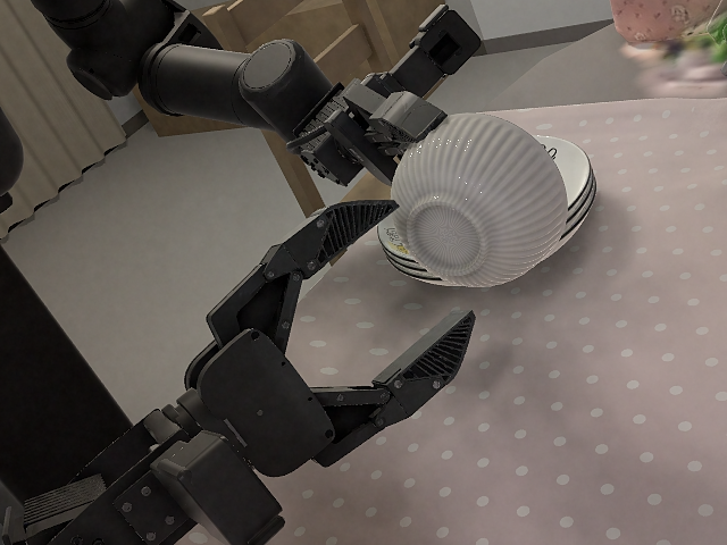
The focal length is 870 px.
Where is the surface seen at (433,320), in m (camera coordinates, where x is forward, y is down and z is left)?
(0.774, 0.043, -0.062)

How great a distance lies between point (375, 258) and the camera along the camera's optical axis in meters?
0.901

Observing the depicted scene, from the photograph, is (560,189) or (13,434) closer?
(560,189)

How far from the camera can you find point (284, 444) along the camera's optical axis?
45.9cm

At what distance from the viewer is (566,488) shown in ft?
1.866

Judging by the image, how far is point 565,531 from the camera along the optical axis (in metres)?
0.542

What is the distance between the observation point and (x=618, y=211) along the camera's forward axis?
79.9 centimetres

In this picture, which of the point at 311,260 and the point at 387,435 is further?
the point at 387,435

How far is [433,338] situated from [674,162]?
429 millimetres

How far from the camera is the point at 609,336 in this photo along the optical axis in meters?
0.669

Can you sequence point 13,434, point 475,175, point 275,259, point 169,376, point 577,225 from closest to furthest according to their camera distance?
point 275,259 → point 475,175 → point 577,225 → point 13,434 → point 169,376

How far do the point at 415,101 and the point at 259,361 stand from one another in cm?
21.9

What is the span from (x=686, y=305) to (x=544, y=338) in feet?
0.362

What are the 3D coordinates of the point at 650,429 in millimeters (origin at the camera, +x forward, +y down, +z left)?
(581, 105, -192)

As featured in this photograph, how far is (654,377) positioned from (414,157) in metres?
0.238

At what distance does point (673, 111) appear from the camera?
0.886 m

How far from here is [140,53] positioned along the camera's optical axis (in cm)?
96.6
